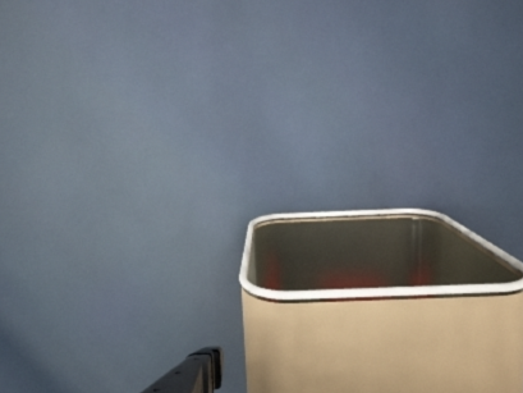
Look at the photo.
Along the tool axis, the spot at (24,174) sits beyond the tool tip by 3.2 cm.
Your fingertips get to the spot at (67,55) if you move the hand 7.6 cm left, 10.5 cm up and 2.6 cm forward.
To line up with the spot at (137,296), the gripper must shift left.
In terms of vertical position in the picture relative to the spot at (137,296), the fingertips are further down.
